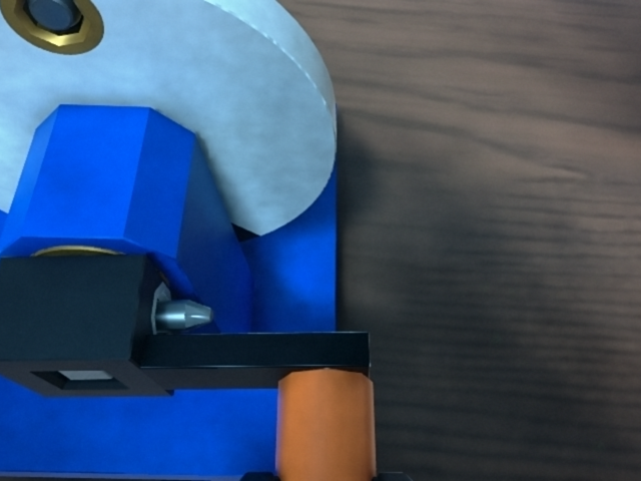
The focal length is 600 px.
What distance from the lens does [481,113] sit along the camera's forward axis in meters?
0.217

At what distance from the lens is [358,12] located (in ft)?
0.793

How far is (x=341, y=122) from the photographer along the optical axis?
0.697 ft

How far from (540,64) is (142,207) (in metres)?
0.185

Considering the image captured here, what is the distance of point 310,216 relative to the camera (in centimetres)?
18.0

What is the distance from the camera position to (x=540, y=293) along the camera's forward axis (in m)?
0.181

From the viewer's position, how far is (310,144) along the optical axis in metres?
0.119

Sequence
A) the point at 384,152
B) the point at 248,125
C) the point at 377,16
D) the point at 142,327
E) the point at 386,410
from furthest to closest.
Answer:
the point at 377,16, the point at 384,152, the point at 386,410, the point at 248,125, the point at 142,327

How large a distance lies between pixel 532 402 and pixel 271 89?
11.4 cm

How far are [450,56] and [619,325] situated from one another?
0.117 meters

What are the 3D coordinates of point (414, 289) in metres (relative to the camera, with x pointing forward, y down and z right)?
(0.181, 0.015, 0.028)

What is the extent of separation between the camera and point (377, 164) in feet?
0.668

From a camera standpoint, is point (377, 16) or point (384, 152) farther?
point (377, 16)

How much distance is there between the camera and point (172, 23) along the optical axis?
0.093 metres

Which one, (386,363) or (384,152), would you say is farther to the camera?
(384,152)

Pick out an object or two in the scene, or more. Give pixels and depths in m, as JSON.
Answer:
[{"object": "crank", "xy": [324, 396], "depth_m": 0.087}]

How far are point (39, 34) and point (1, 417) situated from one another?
0.327 feet

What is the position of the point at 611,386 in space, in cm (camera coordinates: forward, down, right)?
(16.8, 4.1, 8.2)
